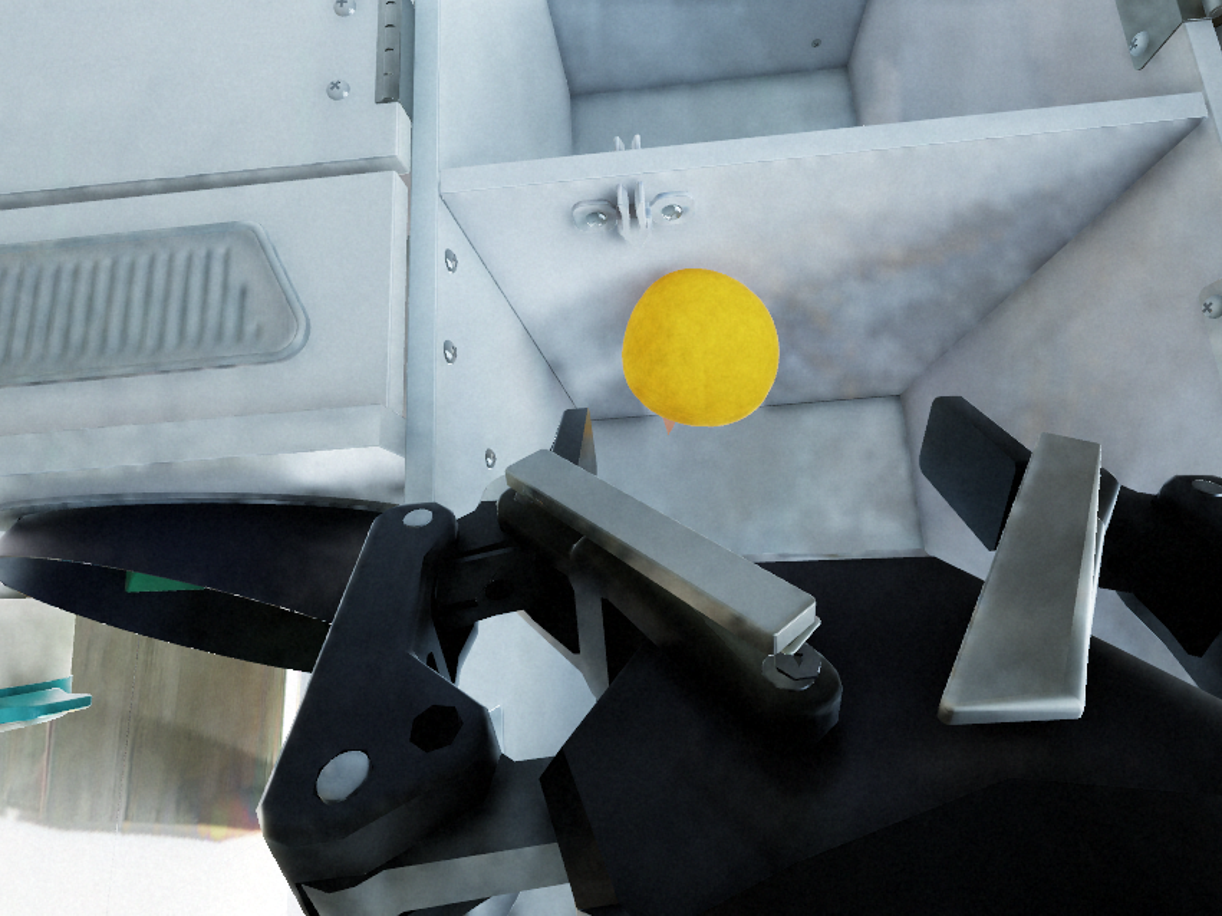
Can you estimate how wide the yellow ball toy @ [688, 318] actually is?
About 6.3 cm.
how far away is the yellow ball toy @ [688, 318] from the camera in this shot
Around 22.3 cm.
